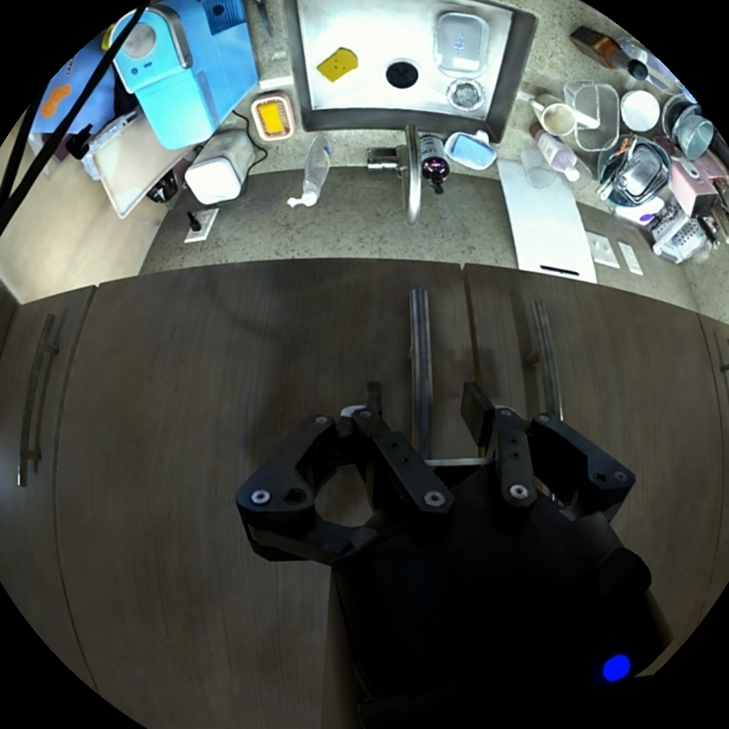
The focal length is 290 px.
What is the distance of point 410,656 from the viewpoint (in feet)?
0.083

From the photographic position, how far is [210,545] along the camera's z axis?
0.530 ft

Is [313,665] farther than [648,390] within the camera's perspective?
No

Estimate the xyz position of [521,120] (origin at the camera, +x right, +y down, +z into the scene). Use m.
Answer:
(0.396, -0.615, 0.478)

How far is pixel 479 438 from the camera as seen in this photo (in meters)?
0.133

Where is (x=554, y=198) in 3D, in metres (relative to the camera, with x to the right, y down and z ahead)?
(0.525, -0.456, 0.595)

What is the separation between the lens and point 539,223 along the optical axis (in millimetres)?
588

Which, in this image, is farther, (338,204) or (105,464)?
(338,204)

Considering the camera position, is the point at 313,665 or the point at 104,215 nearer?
the point at 313,665

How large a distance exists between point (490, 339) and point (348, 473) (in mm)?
142

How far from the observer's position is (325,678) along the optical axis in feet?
0.114

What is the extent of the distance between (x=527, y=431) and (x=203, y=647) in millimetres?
284

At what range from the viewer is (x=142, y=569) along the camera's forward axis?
0.149 meters

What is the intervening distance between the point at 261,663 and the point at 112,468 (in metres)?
0.202

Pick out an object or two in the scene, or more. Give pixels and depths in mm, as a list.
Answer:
- clear container (589, 128): 421 mm
- canister (216, 181): 535 mm

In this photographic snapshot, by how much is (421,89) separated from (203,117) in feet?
2.027

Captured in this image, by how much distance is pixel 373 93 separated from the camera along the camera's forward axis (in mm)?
574

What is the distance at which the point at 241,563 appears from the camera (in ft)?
0.520
